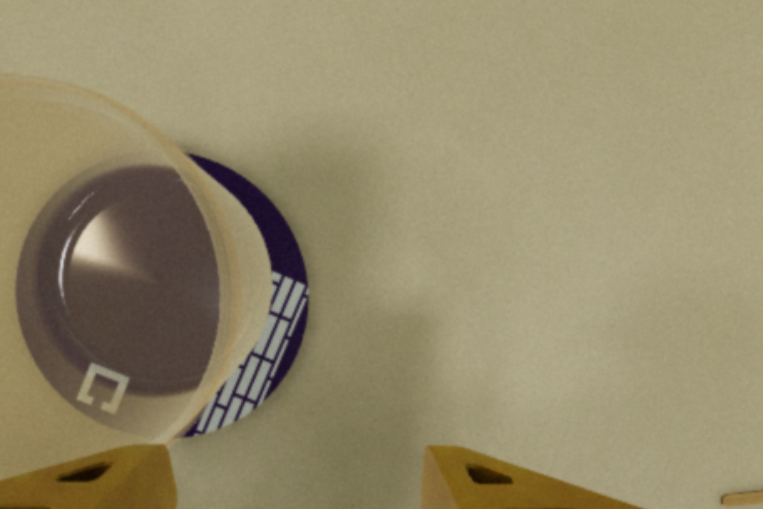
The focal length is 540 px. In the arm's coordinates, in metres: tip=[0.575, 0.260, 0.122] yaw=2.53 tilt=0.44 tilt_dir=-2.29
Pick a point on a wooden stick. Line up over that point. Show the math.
Wooden stick: pixel (745, 498)
Going straight down, the gripper lands at: (311, 344)
Error right in the picture ~ 0.196 m
Error up in the picture ~ -0.072 m
Picture right, in the arm's axes = (cos(yaw), sin(yaw)) = (cos(2.53), sin(2.53)) = (-0.819, 0.574)
Picture up, in the arm's axes = (-sin(yaw), cos(yaw)) = (-0.574, -0.819)
Move = error right * picture right + error up * picture up = 0.196 * (-0.819, 0.574) + (-0.072) * (-0.574, -0.819) = (-0.119, 0.171) m
New position = tip + move = (0.575, 0.260) + (-0.119, 0.171) = (0.456, 0.431) m
Length of the move = sqrt((-0.119)**2 + 0.171**2) = 0.208 m
Already lined up (within 0.02 m)? 0.208 >= 0.02, so no
